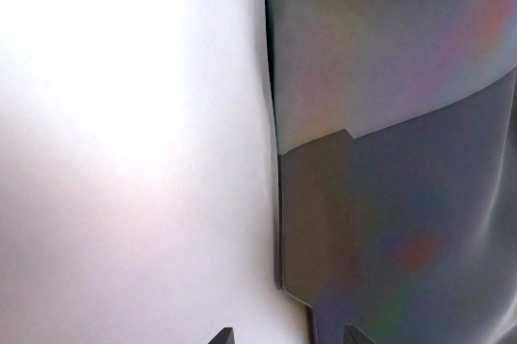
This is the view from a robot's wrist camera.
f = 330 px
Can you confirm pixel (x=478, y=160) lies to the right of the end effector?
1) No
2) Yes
2) Yes
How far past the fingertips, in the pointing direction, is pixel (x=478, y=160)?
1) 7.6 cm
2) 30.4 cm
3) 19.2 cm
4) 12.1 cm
4) 12.1 cm
